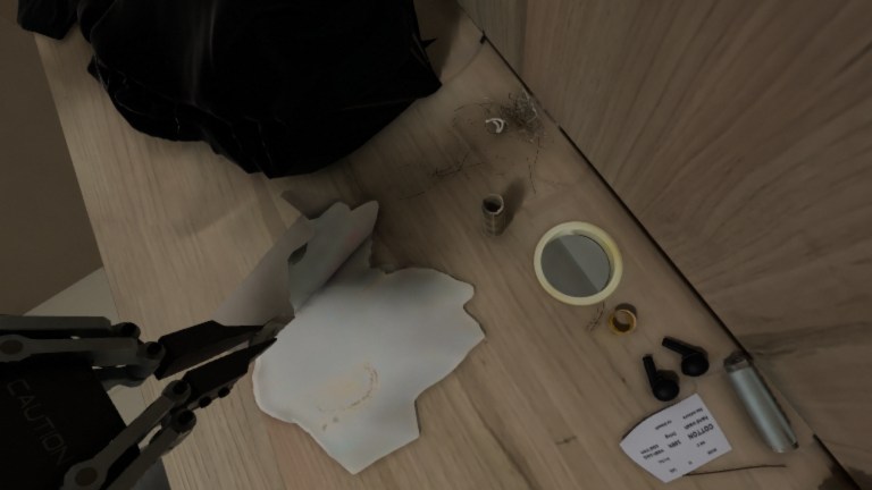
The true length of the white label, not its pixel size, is 0.066 m.
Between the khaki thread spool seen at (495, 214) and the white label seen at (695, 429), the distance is 0.216 m.
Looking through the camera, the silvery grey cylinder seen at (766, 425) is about 0.282 m away.
